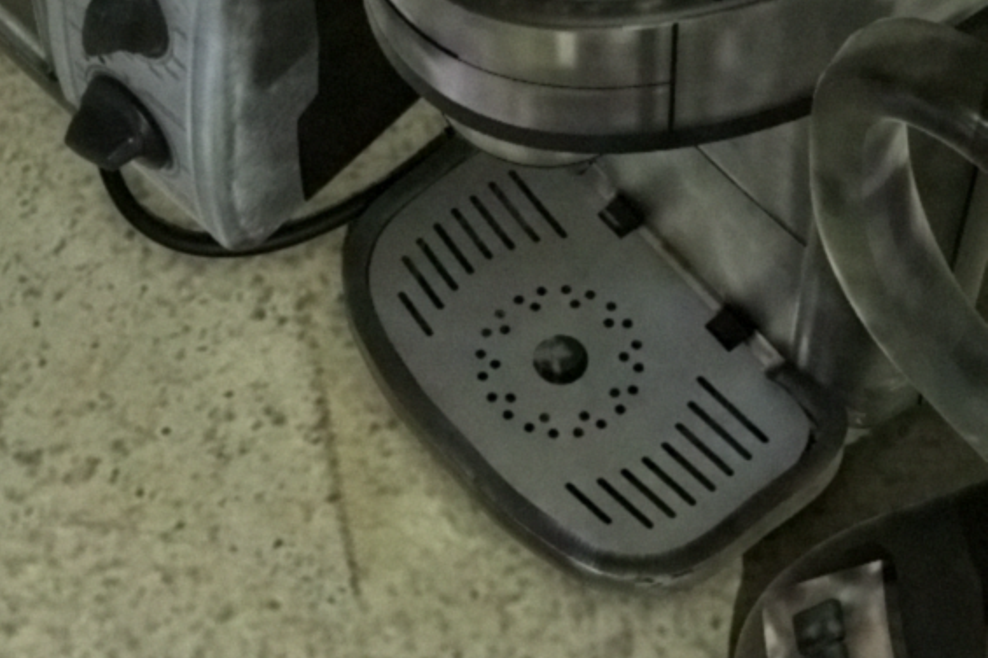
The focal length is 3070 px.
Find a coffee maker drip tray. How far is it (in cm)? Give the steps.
Location: (635, 282)
Edge pixels: (425, 189), (732, 511)
Size in pixels = sqrt((732 - 425)**2 + (511 - 189)**2) = 445 px
Physical size ~ 15.2 cm
Distance from the camera = focal length * physical size / size in pixels = 3070 * 15.2 / 445 = 104.9 cm
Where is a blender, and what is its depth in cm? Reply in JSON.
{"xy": [880, 196], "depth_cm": 73.6}
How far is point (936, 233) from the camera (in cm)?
88.7
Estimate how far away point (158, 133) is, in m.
0.96
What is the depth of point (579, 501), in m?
0.98
